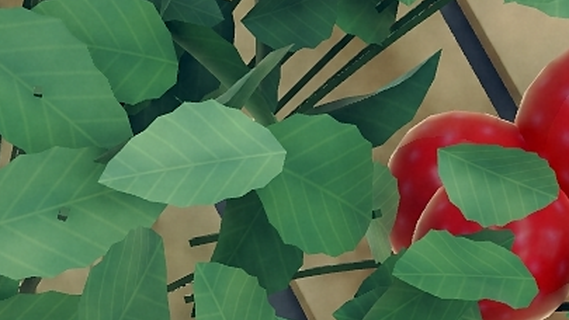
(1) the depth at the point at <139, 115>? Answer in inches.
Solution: 27.5
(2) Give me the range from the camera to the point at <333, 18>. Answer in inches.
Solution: 27.5
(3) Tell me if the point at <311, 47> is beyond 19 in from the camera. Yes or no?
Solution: yes
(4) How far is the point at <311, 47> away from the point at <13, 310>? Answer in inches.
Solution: 3.3
